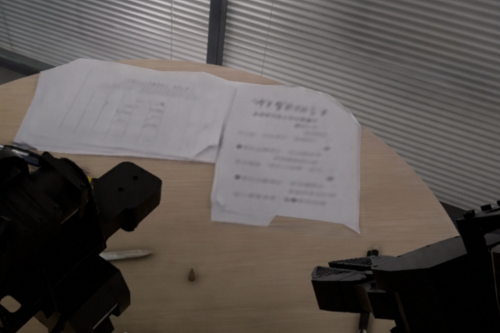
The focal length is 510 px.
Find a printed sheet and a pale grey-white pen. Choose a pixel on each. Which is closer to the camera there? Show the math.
Printed sheet: pixel (272, 138), depth ~ 82.3 cm
Pale grey-white pen: pixel (116, 256), depth ~ 63.7 cm
Comparison: 63.7 < 82.3
Closer: pale grey-white pen
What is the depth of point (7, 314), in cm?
36.8
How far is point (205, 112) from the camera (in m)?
0.863
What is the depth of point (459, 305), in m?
0.286
